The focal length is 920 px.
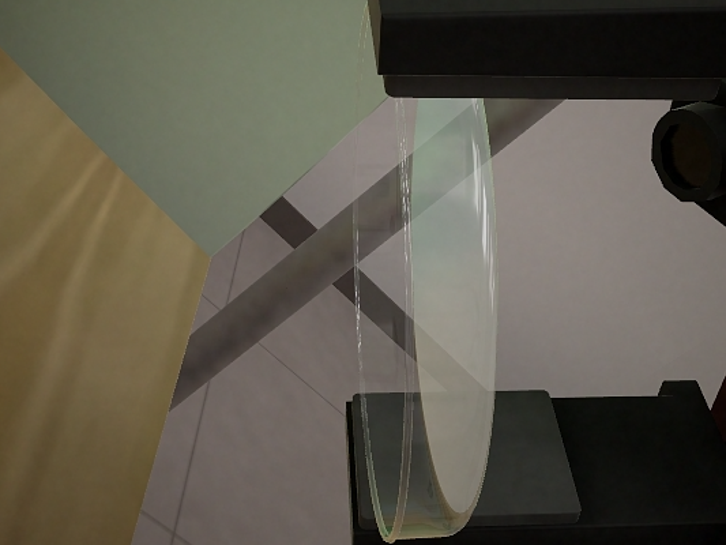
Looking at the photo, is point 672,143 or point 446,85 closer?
point 446,85

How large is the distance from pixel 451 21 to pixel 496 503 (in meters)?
0.087

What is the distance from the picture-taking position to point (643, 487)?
6.14 inches

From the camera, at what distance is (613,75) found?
0.312ft

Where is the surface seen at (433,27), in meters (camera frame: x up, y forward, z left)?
(0.024, 0.090, -0.007)

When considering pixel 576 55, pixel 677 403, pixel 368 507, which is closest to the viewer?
pixel 576 55

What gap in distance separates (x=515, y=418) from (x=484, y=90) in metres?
0.082

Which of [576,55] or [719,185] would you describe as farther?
[719,185]

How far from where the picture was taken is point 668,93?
0.320 ft

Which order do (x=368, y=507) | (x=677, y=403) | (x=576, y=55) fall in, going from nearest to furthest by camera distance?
(x=576, y=55) → (x=368, y=507) → (x=677, y=403)

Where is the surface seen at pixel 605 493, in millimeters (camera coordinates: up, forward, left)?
(-38, 155, -41)

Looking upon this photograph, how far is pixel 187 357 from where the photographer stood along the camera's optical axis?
0.414 m

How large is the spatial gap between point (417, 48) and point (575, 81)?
0.018 metres

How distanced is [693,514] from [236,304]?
0.277 meters

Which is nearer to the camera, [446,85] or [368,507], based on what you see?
[446,85]

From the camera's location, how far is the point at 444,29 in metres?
0.091

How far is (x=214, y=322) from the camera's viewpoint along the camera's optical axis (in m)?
0.410

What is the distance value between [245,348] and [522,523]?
0.273 m

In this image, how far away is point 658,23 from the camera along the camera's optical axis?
0.300 ft

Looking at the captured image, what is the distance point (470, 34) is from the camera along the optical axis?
0.299ft

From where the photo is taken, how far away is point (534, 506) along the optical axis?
0.149 meters

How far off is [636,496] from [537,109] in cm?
22.3

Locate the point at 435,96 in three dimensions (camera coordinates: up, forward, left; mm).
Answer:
(19, 96, -8)
